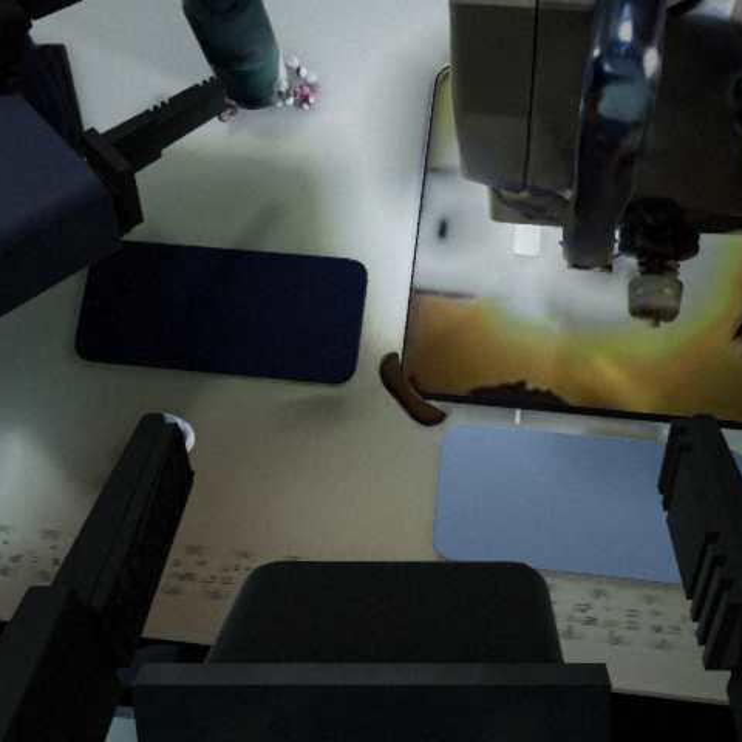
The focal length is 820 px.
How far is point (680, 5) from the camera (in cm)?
19.1
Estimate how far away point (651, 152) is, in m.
0.240
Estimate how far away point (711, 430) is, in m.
0.134
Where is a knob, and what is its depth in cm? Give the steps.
Position in the image: (653, 303)
Endpoints: (627, 302), (681, 302)
Size in pixels = 681 - 627 = 54 px
True size ≈ 1.8 cm
Distance from the camera = focal length × true size / size in pixels = 820 × 1.8 / 54 = 27.3 cm
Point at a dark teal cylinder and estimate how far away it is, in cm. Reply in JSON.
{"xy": [251, 40], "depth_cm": 39.9}
